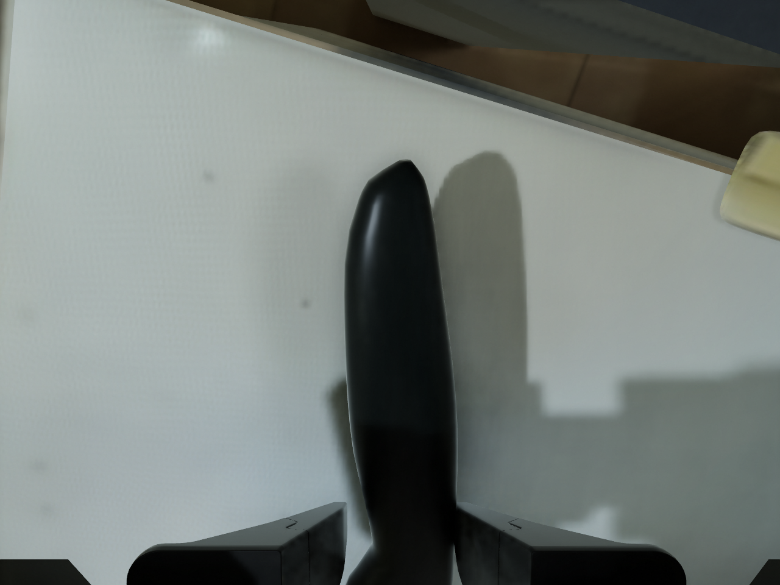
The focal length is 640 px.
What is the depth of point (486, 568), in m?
0.149
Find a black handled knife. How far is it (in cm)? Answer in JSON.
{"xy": [396, 442], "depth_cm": 16.5}
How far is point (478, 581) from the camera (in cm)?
15.7
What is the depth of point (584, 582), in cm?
11.9
